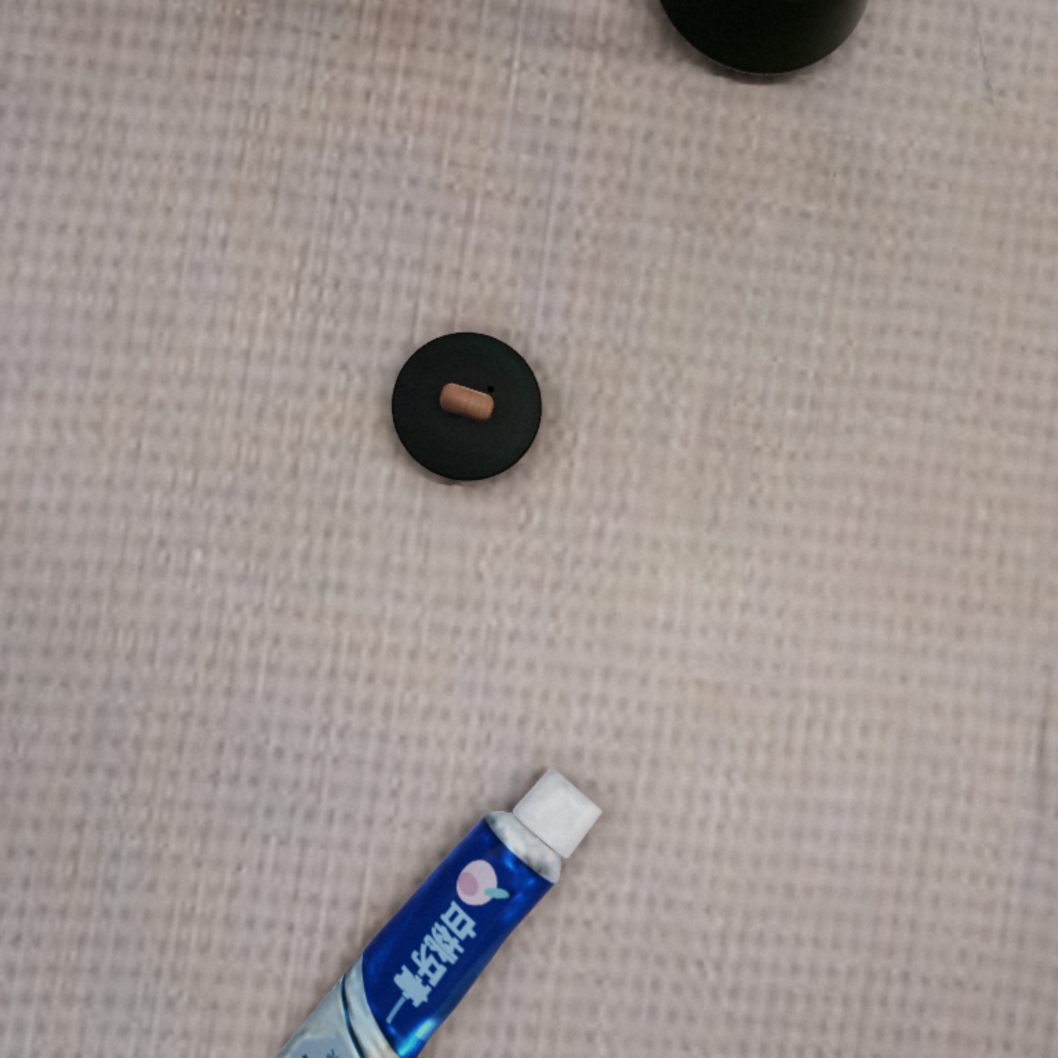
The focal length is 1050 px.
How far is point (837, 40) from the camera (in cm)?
45.0
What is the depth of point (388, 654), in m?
0.44
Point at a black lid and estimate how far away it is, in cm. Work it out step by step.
Location: (453, 411)
Edges: (391, 406), (542, 406)
Apparent span = 542 - 391 = 151 px
Physical span ≈ 6.1 cm
Distance from the camera = focal length · physical span / apparent span = 1050 · 6.1 / 151 = 42.4 cm
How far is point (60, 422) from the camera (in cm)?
43.0
